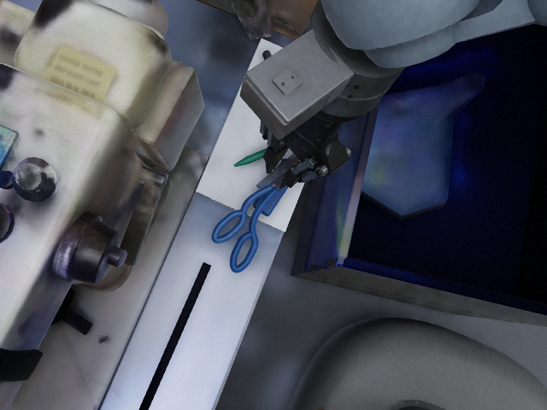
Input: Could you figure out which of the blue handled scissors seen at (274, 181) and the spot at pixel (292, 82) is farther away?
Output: The blue handled scissors seen at (274, 181) is further.
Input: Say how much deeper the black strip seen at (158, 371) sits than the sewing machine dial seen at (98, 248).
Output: 18.6 cm.
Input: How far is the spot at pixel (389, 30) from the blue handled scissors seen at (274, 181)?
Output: 30.7 cm or so.
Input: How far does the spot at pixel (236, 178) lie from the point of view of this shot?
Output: 61.8 cm, roughly.
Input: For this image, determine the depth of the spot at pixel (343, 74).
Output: About 34.9 cm.
